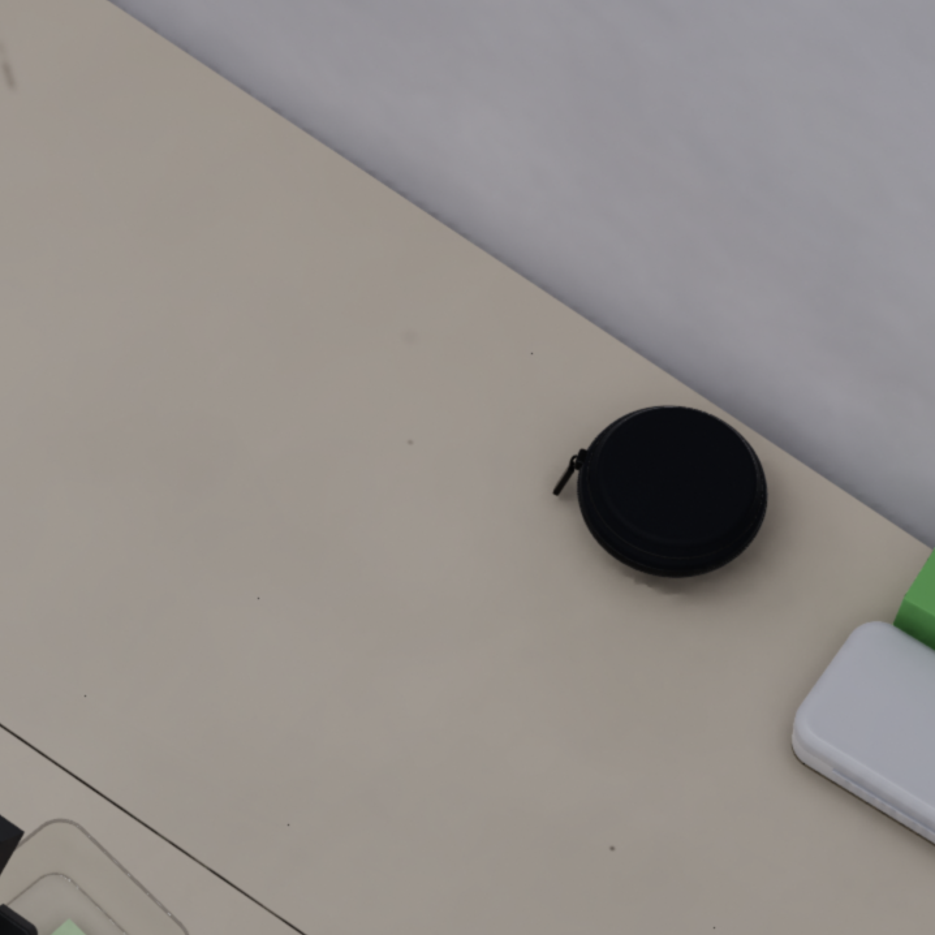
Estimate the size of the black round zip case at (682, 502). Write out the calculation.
Physical size ≈ 9.9 cm
Edges: (610, 424), (734, 559)
Size in pixels = sqrt((734 - 610)^2 + (559 - 424)^2) = 183 px
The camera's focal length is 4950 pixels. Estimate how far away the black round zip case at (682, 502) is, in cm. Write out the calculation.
Depth = focal length * physical size / size in pixels = 4950 * 9.9 / 183 = 267.8 cm
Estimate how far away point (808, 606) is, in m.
2.659
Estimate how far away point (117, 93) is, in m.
2.756
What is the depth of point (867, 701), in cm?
259.9
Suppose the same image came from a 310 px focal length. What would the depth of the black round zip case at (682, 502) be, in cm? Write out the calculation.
Depth = focal length * physical size / size in pixels = 310 * 9.9 / 183 = 16.8 cm
